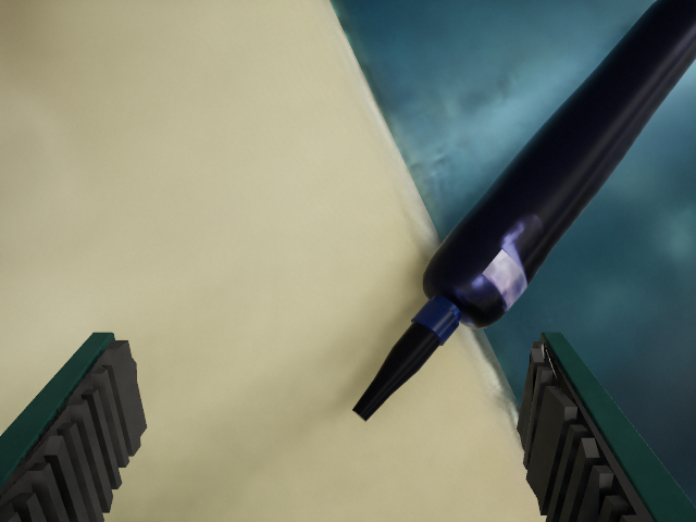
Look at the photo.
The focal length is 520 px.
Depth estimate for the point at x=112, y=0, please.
The point at x=112, y=0 sits about 0.191 metres away.
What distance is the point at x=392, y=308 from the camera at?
0.222 metres from the camera.
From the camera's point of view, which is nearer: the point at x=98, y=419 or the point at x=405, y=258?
It looks like the point at x=98, y=419 is nearer.
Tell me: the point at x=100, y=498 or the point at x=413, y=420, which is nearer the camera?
The point at x=100, y=498 sits closer.
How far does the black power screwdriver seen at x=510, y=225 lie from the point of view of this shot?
0.203 metres.
